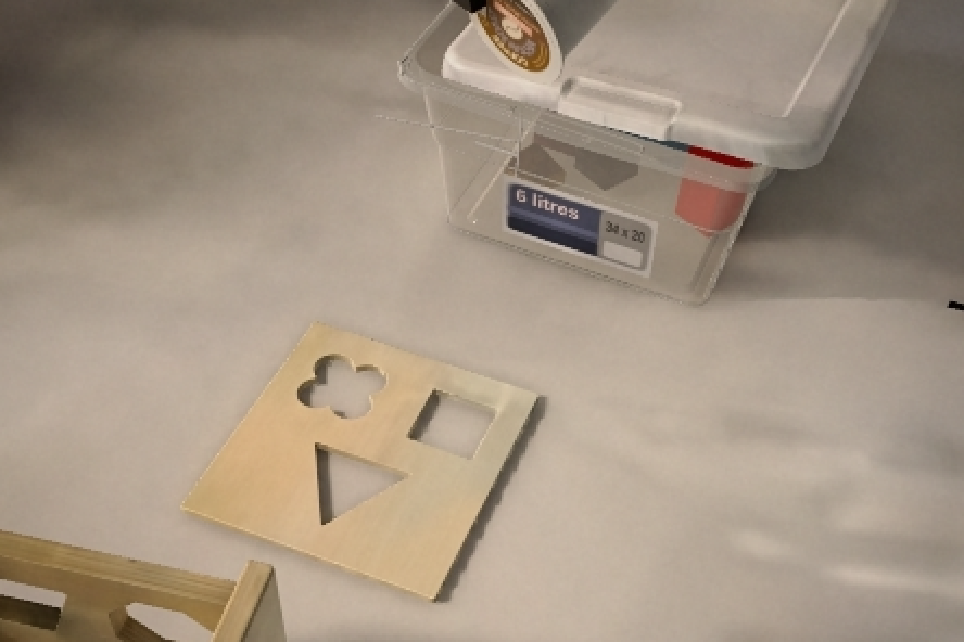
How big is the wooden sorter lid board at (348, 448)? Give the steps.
Physical span ≈ 12.8 cm
Edges: (248, 412), (488, 499)
Span in pixels = √((488 − 248)² + (499 − 412)²) = 255 px
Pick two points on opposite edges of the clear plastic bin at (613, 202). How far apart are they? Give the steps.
Physical span ≈ 17.7 cm
Edges: (425, 101), (727, 255)
Span in pixels = √((727 − 425)² + (255 − 101)²) = 339 px
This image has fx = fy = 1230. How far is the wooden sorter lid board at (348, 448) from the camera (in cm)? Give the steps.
Depth = focal length × physical span / span in pixels = 1230 × 12.8 / 255 = 61.7 cm
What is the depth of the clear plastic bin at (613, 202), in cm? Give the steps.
Depth = focal length × physical span / span in pixels = 1230 × 17.7 / 339 = 64.2 cm
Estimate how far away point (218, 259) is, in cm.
67.6
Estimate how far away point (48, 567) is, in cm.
40.1
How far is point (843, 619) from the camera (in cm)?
57.2
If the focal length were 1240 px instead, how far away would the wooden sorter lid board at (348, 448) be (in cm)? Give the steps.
Depth = focal length × physical span / span in pixels = 1240 × 12.8 / 255 = 62.2 cm
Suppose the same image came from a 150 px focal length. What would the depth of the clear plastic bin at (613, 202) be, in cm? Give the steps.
Depth = focal length × physical span / span in pixels = 150 × 17.7 / 339 = 7.8 cm
